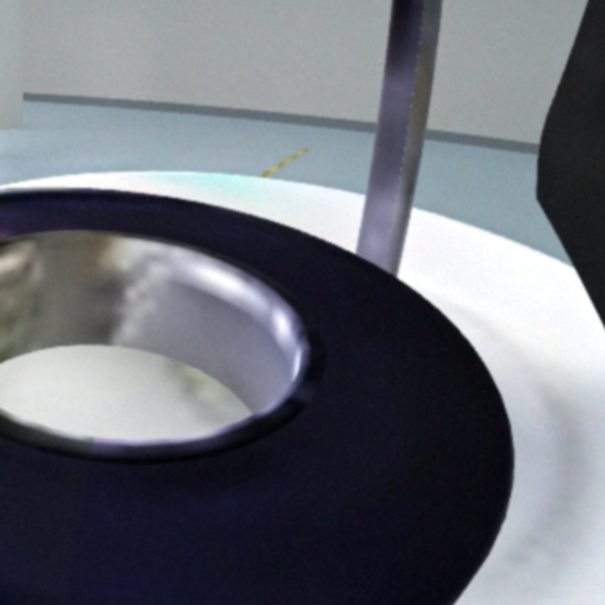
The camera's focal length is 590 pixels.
What's the depth to the spot at pixel x=257, y=572? -> 37 mm
What's the distance to the dark tape roll seen at x=4, y=587 from the camera position? -> 30 mm
Tell me the distance between the camera and the spot at pixel x=579, y=348. -> 118 mm
Roughly how much farther back than the spot at pixel x=595, y=267 is the spot at pixel x=429, y=76? -> 28 mm
Who's farther from the camera here, the spot at pixel x=348, y=348 or the spot at pixel x=454, y=595? -> the spot at pixel x=348, y=348
Give me the depth of the spot at pixel x=168, y=343. -> 85 mm
Find the distance between the dark tape roll seen at x=4, y=587 and the spot at pixel x=257, y=572. -> 16 mm
